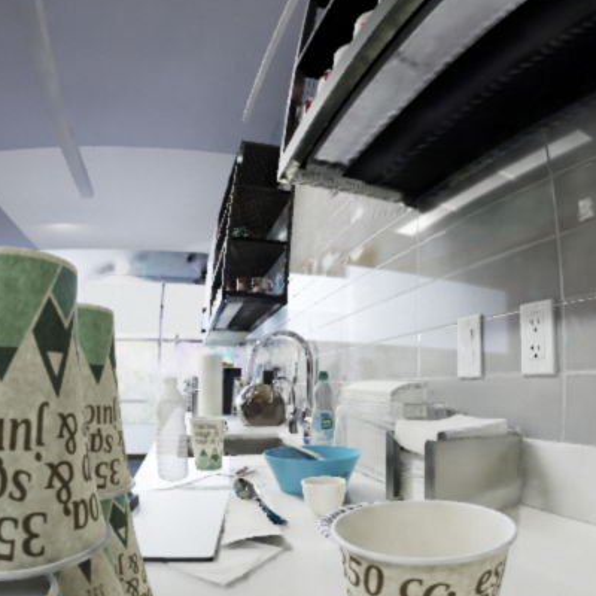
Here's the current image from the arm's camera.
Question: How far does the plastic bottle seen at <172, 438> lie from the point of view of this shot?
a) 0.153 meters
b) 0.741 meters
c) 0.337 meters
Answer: b

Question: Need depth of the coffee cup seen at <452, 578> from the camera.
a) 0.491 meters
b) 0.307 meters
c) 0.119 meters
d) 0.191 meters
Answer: c

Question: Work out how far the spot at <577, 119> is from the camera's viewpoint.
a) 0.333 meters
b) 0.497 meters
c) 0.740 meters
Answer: b

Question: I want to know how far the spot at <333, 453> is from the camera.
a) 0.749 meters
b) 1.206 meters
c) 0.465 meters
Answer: a

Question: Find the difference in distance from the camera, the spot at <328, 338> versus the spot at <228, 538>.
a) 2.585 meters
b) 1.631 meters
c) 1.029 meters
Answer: c

